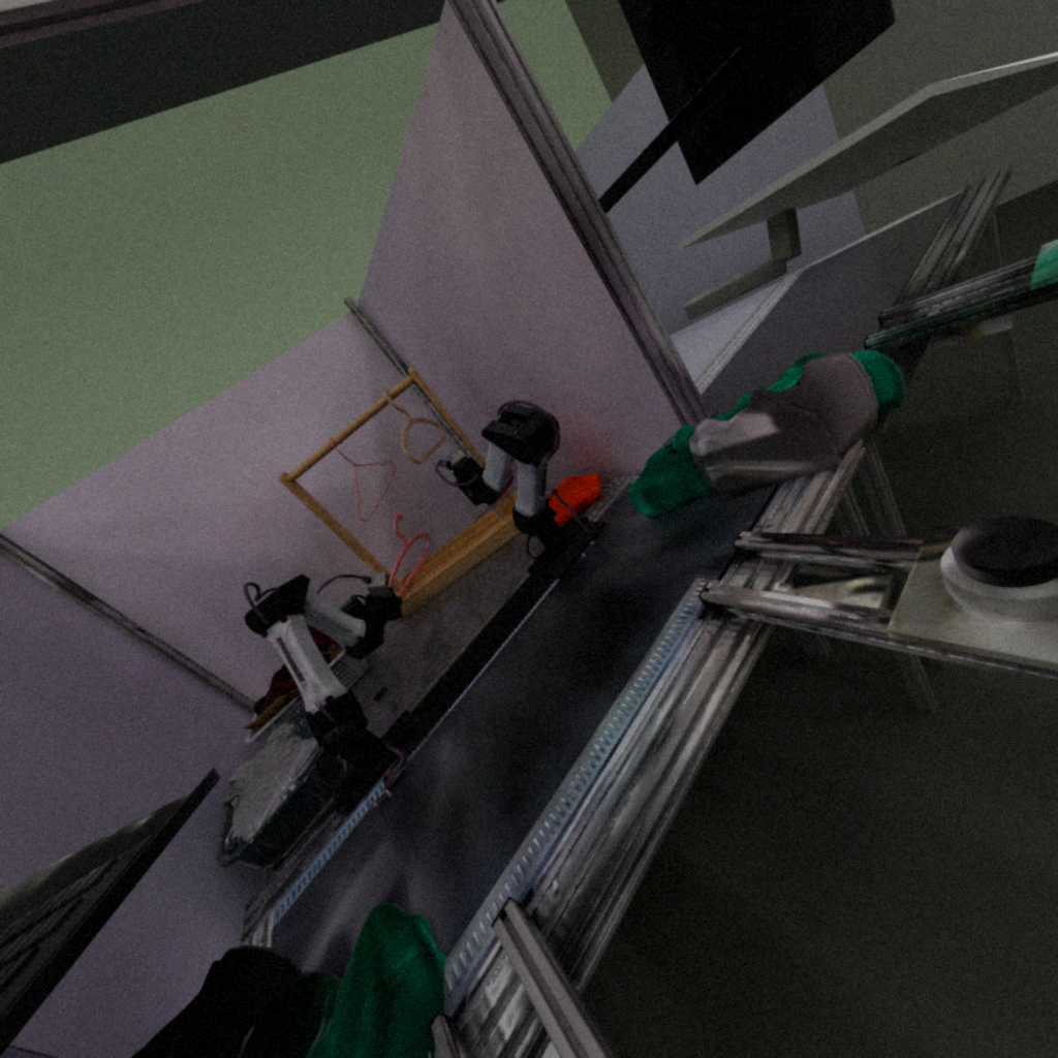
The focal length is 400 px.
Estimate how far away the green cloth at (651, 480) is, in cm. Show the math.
Real size: about 13.9 cm
Endpoints: (628, 490), (695, 462)
Size in pixels = sqrt((695 - 628)^2 + (490 - 462)^2) = 73 px
Depth = focal length * real size / size in pixels = 400 * 13.9 / 73 = 76.2 cm
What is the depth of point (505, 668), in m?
0.796
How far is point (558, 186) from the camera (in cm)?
73.5
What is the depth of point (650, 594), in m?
0.702
